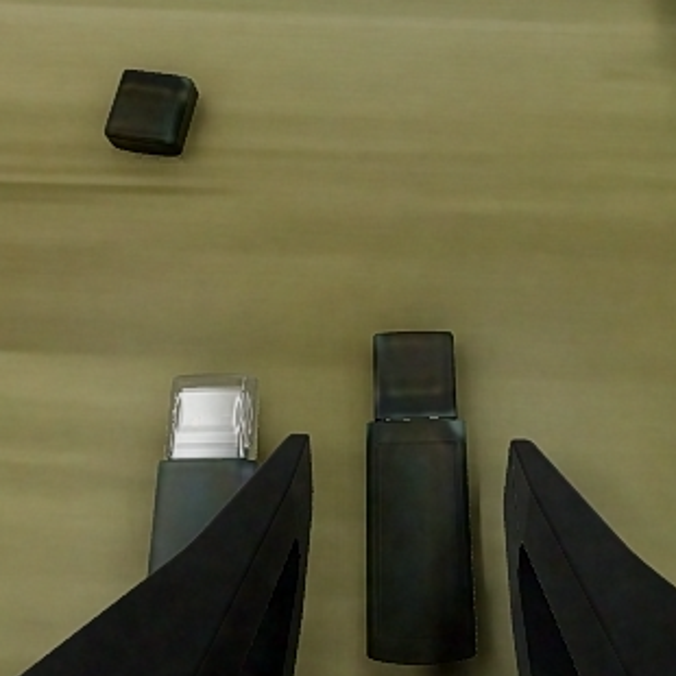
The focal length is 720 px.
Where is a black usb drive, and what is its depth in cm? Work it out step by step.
Location: (417, 605)
Endpoints: (366, 541), (471, 541)
Size in the image = 471 - 366 = 105 px
Actual size: about 1.9 cm
Distance from the camera = focal length * actual size / size in the image = 720 * 1.9 / 105 = 13.0 cm
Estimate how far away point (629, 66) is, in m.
0.174
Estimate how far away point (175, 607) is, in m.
0.064
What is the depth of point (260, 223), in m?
0.161
